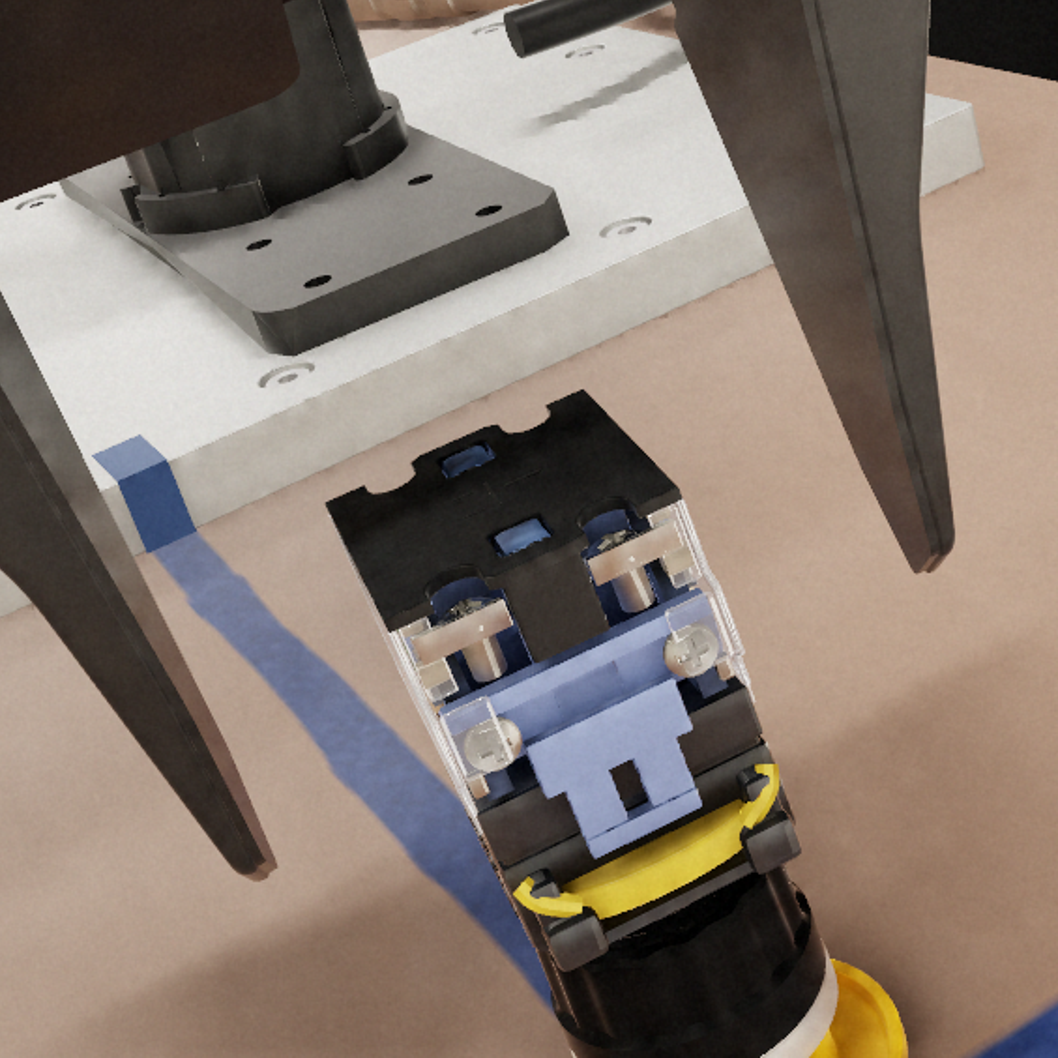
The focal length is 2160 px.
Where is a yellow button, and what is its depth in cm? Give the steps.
Position in the image: (596, 654)
Opposite edges: (477, 838), (756, 715)
Span in the image = √((756 - 477)² + (838 - 715)²) = 305 px
Physical span ≈ 2.8 cm
Distance = focal length · physical span / span in the image = 2160 · 2.8 / 305 = 19.8 cm
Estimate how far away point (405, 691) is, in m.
0.339
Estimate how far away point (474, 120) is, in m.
0.570
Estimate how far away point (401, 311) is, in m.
0.449
